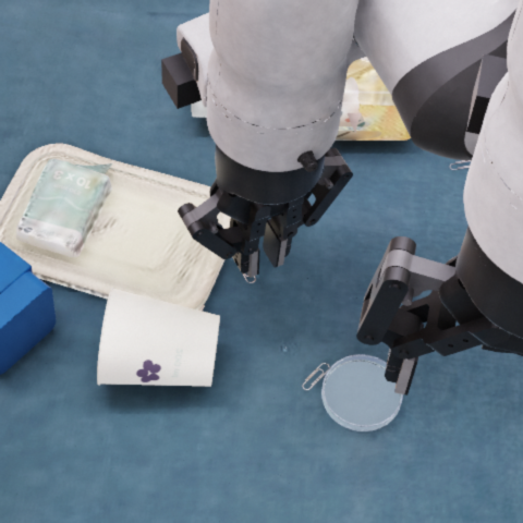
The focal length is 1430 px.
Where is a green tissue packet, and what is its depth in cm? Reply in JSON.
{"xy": [65, 204], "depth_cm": 110.3}
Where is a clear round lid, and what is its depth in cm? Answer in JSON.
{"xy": [369, 410], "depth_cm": 105.8}
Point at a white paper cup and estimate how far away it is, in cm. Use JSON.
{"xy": [177, 336], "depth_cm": 101.4}
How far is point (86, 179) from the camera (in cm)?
111.7
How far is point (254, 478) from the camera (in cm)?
102.0
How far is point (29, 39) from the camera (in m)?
1.22
